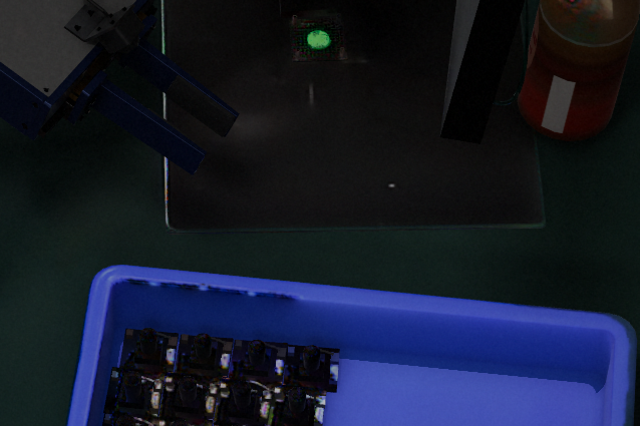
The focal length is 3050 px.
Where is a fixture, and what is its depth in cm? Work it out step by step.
Position in the image: (322, 35)
Edges: (290, 31), (344, 29)
Span in the image = sqrt((344 - 290)^2 + (31 - 29)^2) = 54 px
Actual span: about 4.2 cm
Distance from the camera = focal length * actual span / span in the image = 3050 * 4.2 / 54 = 237.2 cm
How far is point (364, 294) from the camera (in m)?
2.118
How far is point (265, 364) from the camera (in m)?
2.139
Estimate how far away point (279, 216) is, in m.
2.230
